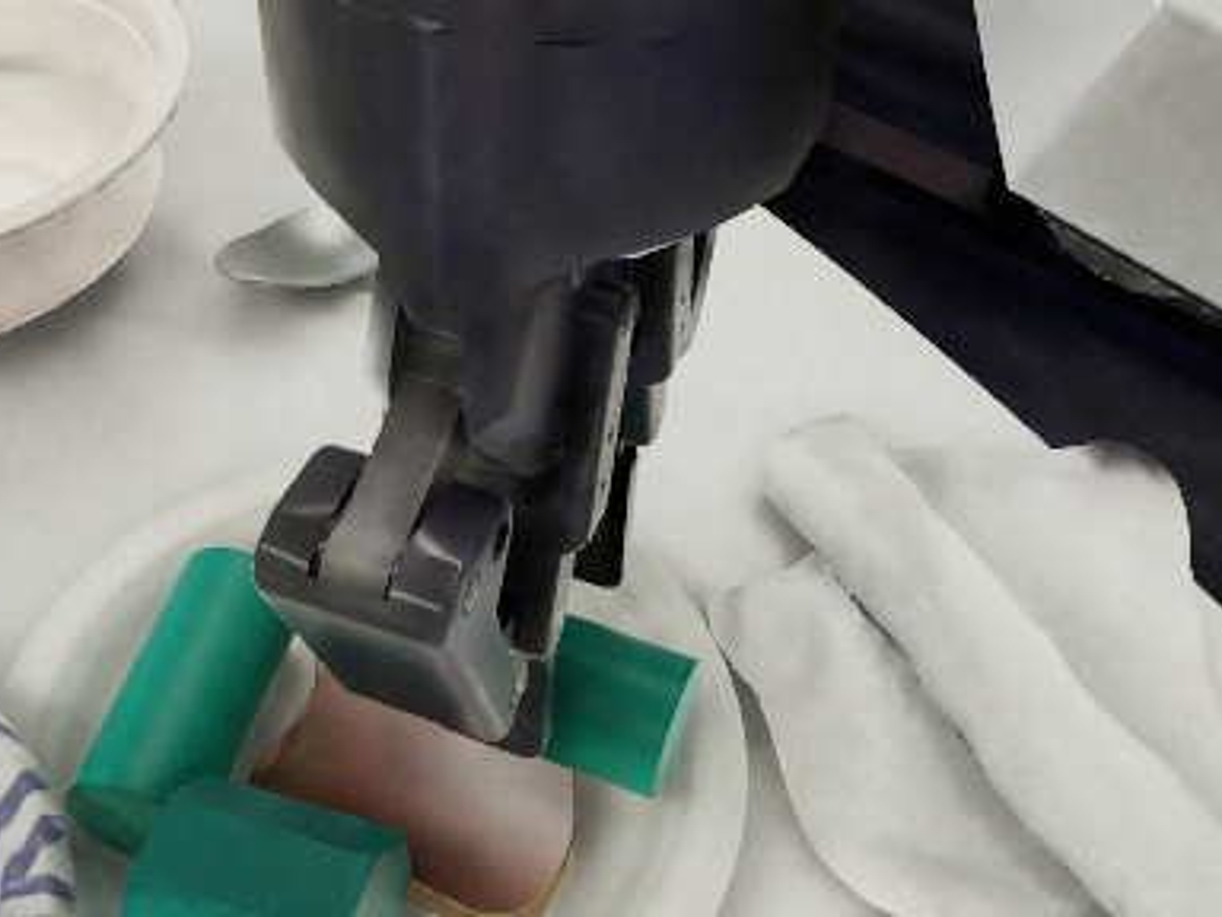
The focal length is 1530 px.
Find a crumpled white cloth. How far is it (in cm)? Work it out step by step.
Location: (1099, 686)
Endpoints: (731, 663), (1206, 663)
Apparent size = 1206 - 731 = 475 px
Actual size ≈ 9.7 cm
Distance from the camera = focal length * actual size / apparent size = 1530 * 9.7 / 475 = 31.2 cm
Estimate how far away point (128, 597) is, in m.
0.33
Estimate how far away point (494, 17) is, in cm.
15.8
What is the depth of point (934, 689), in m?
0.32
